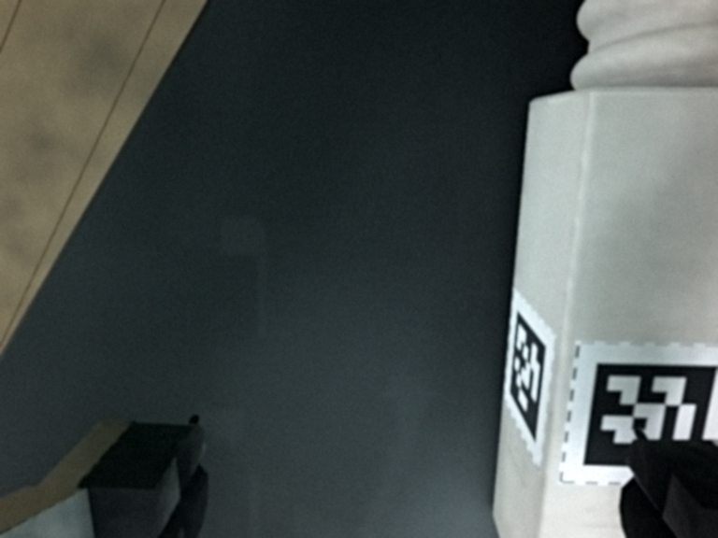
Query: The spot at pixel (496, 208) closer than the spot at pixel (614, 436)? (yes/no)
Result: no
Query: depth check: the spot at pixel (258, 261) vs the spot at pixel (561, 515), which is farther
Result: spot at pixel (258, 261)
Query: Could you figure out which of the spot at pixel (470, 416) and the spot at pixel (67, 26) is farther away?
Result: spot at pixel (67, 26)
